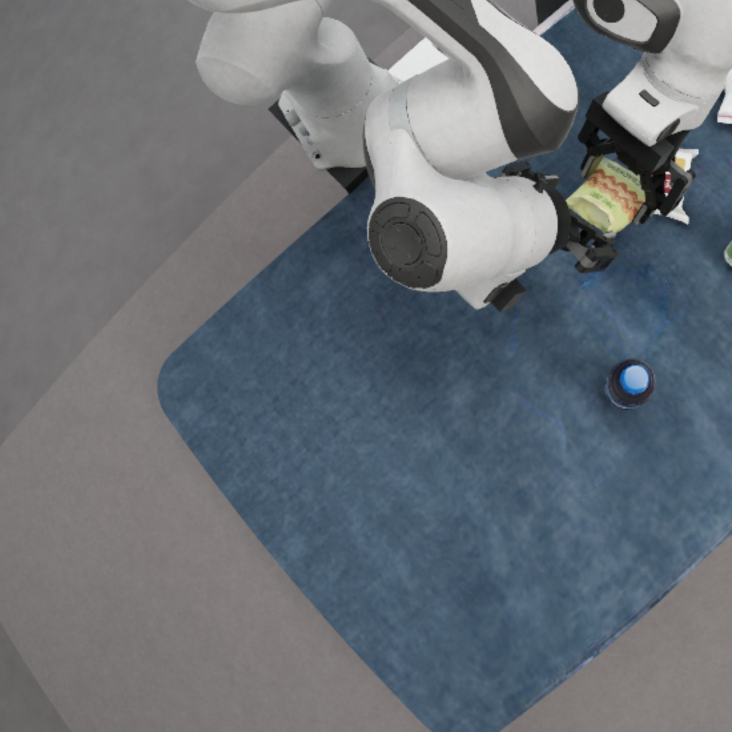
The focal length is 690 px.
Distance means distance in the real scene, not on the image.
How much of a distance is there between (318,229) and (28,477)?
60.45 inches

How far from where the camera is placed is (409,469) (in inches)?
36.68

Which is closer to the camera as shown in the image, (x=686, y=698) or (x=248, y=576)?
(x=686, y=698)

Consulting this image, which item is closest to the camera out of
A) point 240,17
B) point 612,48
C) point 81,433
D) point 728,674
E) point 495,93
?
point 495,93

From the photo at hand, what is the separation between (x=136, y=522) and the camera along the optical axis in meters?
1.890

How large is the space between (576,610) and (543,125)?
64.5 centimetres

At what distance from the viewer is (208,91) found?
200.4 cm

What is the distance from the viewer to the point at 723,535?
80.0cm

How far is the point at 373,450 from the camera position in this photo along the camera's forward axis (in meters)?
0.949

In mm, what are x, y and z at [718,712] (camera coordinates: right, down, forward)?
(807, 876, 1394)

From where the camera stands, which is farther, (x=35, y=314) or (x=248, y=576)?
(x=35, y=314)

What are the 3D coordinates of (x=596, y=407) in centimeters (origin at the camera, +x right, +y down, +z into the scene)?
(29.8, 5.9, 86.8)

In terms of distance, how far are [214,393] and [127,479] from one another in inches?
40.93

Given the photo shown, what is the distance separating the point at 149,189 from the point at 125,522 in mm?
988

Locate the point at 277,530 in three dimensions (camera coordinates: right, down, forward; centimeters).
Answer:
(-12.8, 23.6, 97.6)

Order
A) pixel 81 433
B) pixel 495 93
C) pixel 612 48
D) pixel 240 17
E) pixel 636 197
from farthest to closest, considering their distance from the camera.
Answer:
pixel 81 433 > pixel 612 48 > pixel 636 197 > pixel 240 17 > pixel 495 93

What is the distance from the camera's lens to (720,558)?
4.732 ft

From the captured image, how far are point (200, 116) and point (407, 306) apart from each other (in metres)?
1.366

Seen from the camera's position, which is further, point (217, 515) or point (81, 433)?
point (81, 433)

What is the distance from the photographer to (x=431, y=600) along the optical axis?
0.902 m

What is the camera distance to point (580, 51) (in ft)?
3.041

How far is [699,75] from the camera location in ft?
1.781

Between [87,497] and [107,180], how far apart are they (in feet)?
3.222
